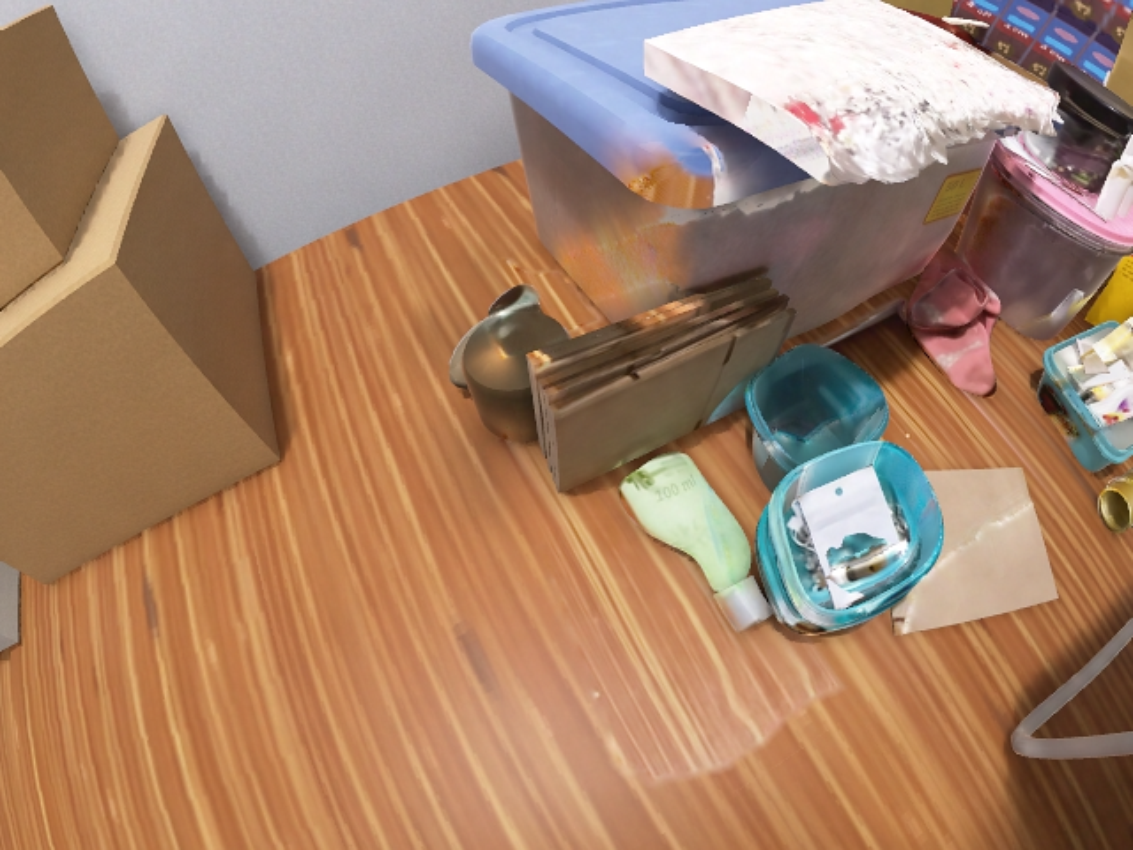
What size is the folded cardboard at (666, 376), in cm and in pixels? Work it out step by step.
Real size ≈ 20.8 cm
Endpoints: (536, 426), (789, 331)
Apparent size = √((789 − 536)² + (426 − 331)²) = 270 px
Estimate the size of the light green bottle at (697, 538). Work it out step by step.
Real size ≈ 12.0 cm
Endpoints: (643, 465), (732, 586)
Apparent size = √((732 − 643)² + (586 − 465)²) = 150 px
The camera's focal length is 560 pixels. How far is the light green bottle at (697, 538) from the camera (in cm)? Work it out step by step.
Depth = focal length × real size ÷ apparent size = 560 × 12.0 ÷ 150 = 44.8 cm
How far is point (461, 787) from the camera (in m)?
0.349
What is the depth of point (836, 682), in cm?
36.5
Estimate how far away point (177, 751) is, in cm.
35.8
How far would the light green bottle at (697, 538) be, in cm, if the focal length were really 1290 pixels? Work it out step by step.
Depth = focal length × real size ÷ apparent size = 1290 × 12.0 ÷ 150 = 103.2 cm
